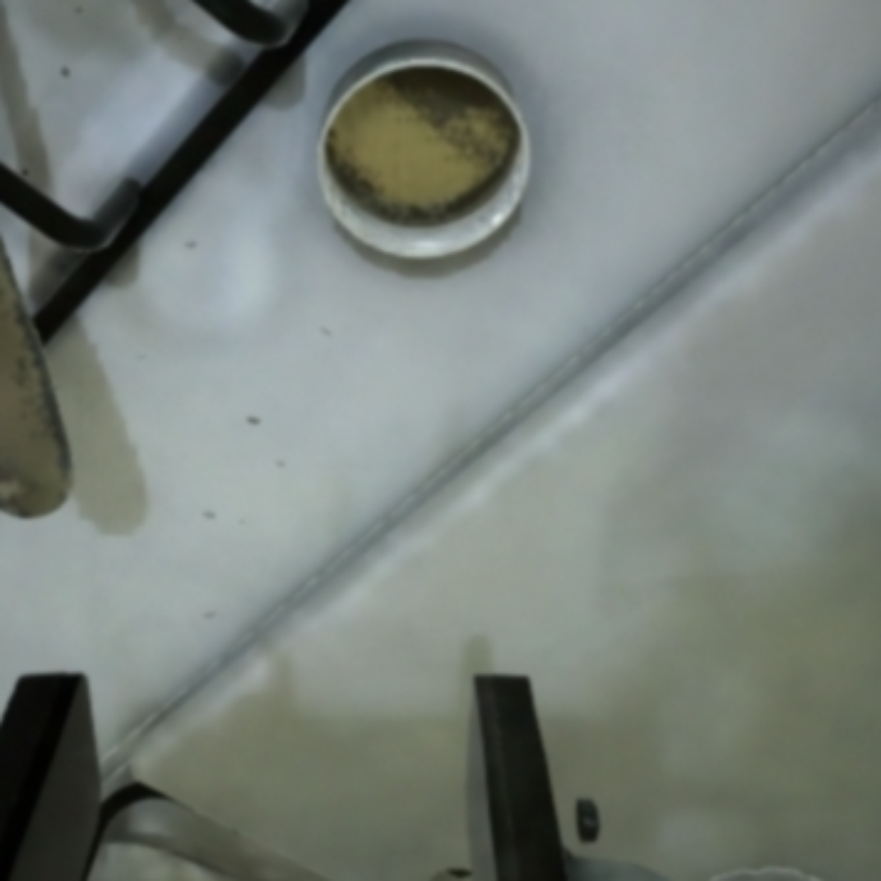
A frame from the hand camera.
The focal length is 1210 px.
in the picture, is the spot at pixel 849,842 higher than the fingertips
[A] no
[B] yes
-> A
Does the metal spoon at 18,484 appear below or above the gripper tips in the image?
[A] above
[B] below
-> A
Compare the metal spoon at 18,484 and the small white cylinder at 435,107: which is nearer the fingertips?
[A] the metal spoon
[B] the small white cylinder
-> A
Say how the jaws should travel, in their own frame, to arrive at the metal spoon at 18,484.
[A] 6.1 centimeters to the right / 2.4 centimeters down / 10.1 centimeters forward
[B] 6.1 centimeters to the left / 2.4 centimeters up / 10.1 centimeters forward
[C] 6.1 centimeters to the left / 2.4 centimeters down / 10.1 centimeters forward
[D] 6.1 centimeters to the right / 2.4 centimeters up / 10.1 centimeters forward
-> C
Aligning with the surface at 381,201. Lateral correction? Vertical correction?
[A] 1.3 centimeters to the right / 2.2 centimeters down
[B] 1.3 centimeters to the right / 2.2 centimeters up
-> B
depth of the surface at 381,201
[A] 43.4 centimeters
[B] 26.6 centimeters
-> B
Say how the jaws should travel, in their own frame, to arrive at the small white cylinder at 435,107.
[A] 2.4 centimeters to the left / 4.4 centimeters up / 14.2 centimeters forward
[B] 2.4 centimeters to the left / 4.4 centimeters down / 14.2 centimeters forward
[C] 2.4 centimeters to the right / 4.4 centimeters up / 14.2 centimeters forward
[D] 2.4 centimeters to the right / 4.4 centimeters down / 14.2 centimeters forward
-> C
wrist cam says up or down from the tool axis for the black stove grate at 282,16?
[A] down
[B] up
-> B
